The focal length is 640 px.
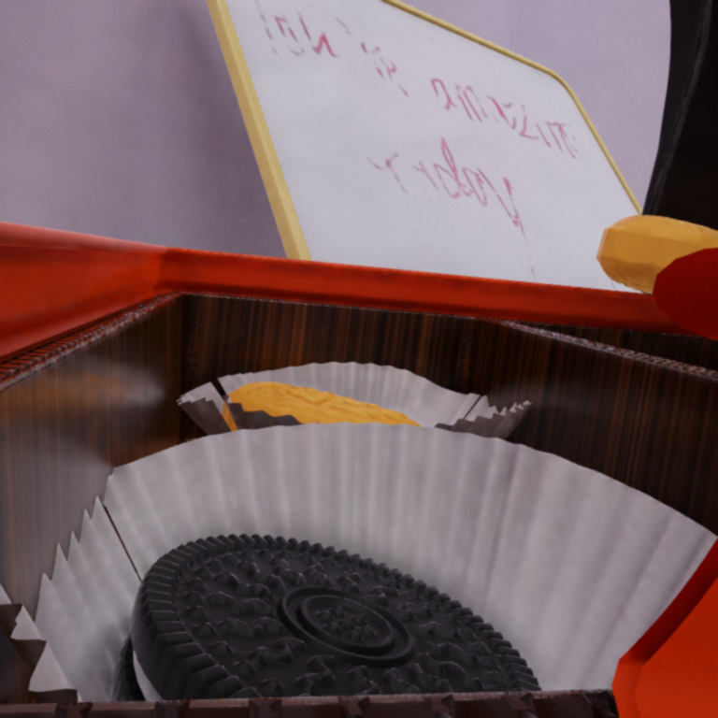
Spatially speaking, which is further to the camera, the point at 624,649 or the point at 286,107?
the point at 286,107

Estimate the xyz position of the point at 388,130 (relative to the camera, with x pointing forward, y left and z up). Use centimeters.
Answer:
(35.5, -1.6, 12.6)

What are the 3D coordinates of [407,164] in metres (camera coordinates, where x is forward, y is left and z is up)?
(0.348, -0.026, 0.106)

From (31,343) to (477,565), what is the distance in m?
0.072

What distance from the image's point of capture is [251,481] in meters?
0.105

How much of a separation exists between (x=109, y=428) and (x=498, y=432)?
87 millimetres

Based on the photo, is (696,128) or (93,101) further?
(93,101)

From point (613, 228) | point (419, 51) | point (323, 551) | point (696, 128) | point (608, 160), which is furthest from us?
point (608, 160)

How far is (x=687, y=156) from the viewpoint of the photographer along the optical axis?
192mm

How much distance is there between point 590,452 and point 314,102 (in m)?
0.252

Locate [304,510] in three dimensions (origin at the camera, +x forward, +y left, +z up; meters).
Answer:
(0.108, 0.009, -0.025)

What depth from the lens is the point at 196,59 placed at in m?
0.395

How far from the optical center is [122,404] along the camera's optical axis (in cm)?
10.4

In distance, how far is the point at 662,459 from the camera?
116 millimetres

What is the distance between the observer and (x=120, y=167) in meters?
0.358

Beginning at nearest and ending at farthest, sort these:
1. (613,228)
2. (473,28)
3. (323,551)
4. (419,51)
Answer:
(323,551) < (613,228) < (419,51) < (473,28)

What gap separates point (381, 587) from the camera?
0.085 m

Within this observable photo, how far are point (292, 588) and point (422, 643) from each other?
1.7 centimetres

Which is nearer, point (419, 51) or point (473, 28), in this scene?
point (419, 51)

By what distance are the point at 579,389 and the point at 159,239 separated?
1.014 feet

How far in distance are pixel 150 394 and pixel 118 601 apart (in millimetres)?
60

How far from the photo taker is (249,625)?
64mm

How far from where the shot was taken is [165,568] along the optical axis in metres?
0.071
